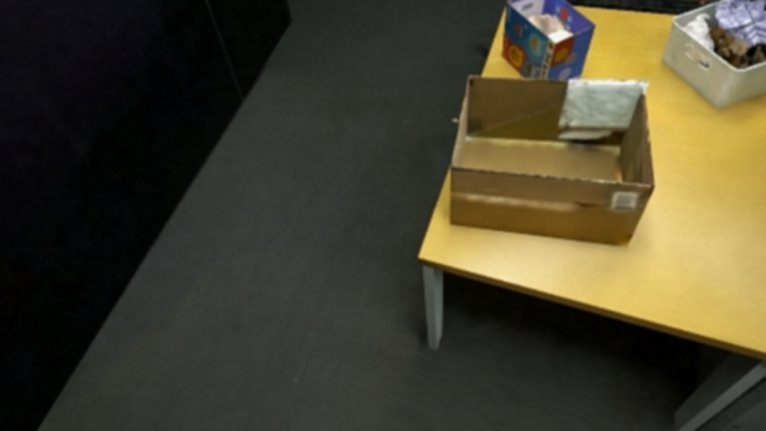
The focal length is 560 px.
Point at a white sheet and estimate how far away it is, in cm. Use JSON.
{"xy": [589, 103], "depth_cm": 159.9}
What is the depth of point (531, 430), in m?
1.956
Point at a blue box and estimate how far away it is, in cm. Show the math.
Pixel: (522, 50)
Endpoints: (504, 30), (592, 37)
Size in pixels = √((592 − 504)² + (37 − 30)²) = 88 px
True size ≈ 28.4 cm
Distance = focal length × true size ÷ size in pixels = 560 × 28.4 ÷ 88 = 180.7 cm
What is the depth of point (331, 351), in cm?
225.3
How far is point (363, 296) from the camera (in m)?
2.377
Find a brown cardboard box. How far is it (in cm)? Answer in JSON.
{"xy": [528, 171], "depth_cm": 172.4}
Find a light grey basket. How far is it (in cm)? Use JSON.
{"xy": [722, 83], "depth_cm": 169.1}
